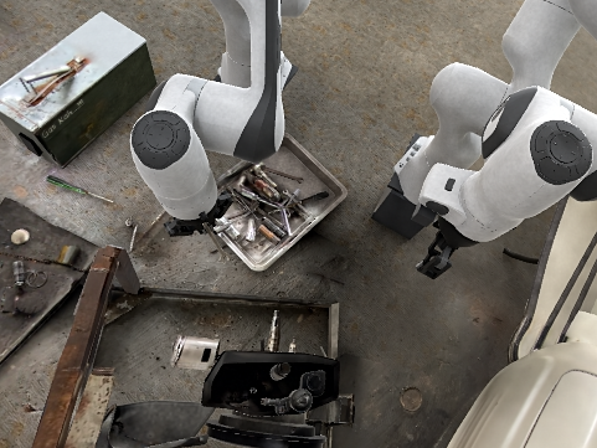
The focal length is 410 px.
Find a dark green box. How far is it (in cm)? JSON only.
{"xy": [102, 67], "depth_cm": 110.1}
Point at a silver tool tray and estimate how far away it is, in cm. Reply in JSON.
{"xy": [252, 252], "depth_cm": 117.5}
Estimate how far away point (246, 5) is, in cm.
50.8
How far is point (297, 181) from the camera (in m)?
1.286
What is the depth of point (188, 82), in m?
0.551
